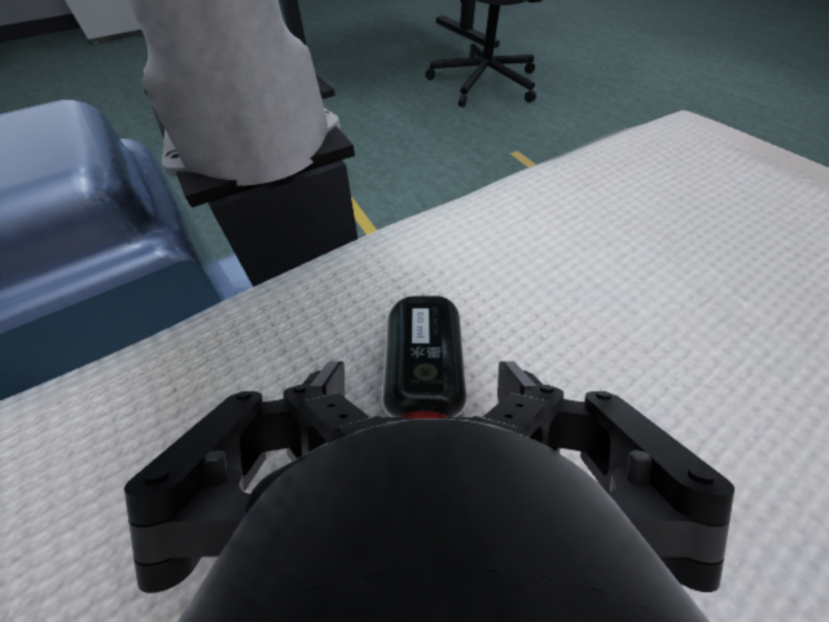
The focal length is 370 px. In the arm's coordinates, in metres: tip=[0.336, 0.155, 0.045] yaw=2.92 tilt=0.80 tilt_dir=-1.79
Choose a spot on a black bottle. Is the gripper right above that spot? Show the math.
Black bottle: pixel (431, 376)
Going straight down, the gripper lands at: (420, 398)
Offset right in the image: about 0.006 m
Offset up in the image: about 0.013 m
Image right, in the arm's axes = (cos(yaw), sin(yaw)) = (cos(2.92), sin(2.92)) = (-0.976, 0.220)
Image up, in the arm's axes = (-sin(yaw), cos(yaw)) = (-0.220, -0.976)
Move = offset right * image right + offset up * image up = 0.006 * (-0.976, 0.220) + 0.013 * (-0.220, -0.976) = (-0.009, -0.011) m
New position = tip + move = (0.336, 0.155) + (-0.009, -0.011) = (0.327, 0.144) m
Distance to move = sqrt((-0.009)^2 + (-0.011)^2) = 0.014 m
Lined up (within 0.02 m)? 0.014 < 0.02, so yes
